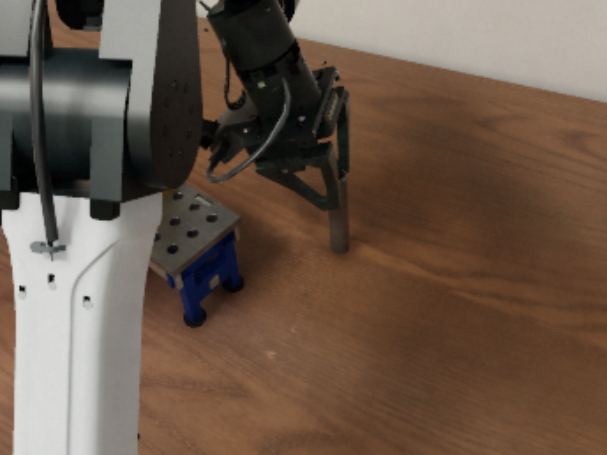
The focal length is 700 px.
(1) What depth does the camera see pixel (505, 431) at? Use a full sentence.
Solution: By my estimate, pixel (505, 431) is 581 mm from the camera.
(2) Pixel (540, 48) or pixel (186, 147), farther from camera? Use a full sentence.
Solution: Given pixel (540, 48) and pixel (186, 147), the farther one from the lens is pixel (540, 48).
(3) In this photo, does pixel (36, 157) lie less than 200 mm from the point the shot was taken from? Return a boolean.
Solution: false
